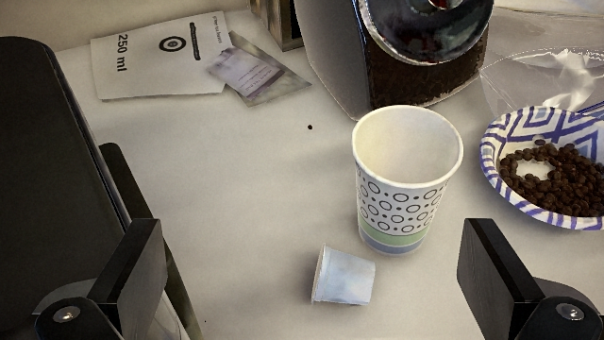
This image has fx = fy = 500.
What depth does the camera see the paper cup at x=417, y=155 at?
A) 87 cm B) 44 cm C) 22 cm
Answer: B
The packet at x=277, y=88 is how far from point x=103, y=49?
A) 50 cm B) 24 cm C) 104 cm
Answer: B
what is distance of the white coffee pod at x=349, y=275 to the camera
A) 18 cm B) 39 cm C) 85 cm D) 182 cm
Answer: B
